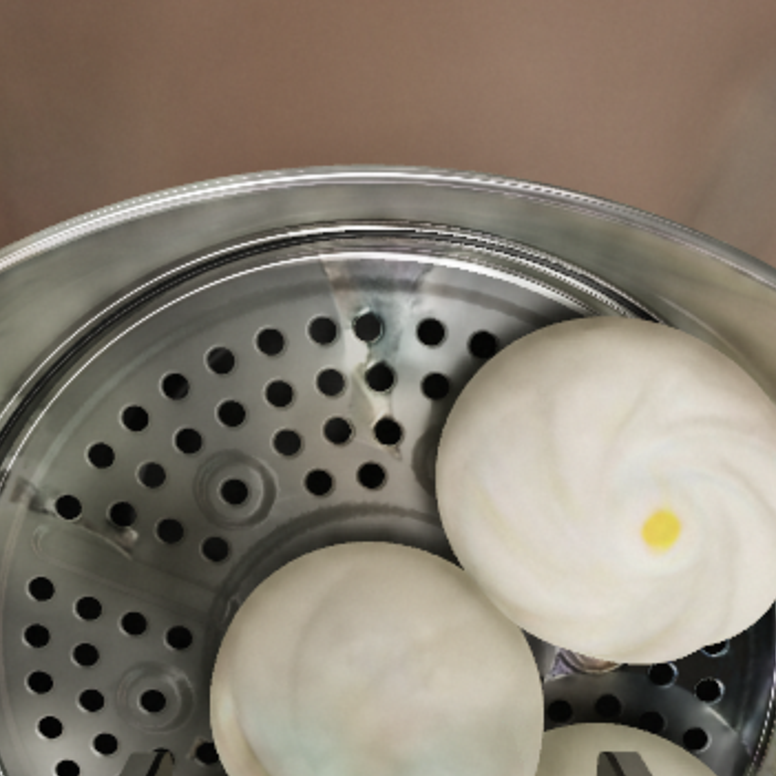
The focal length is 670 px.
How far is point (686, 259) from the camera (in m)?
0.099
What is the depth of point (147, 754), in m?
0.130
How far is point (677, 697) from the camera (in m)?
0.188
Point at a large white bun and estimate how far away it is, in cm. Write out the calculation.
Position in the image: (606, 540)
Endpoints: (545, 640), (696, 338)
Size in pixels = √((696 - 545)² + (640 - 338)²) = 338 px
True size ≈ 7.2 cm
Depth = focal length · true size / size in pixels = 670 · 7.2 / 338 = 14.3 cm
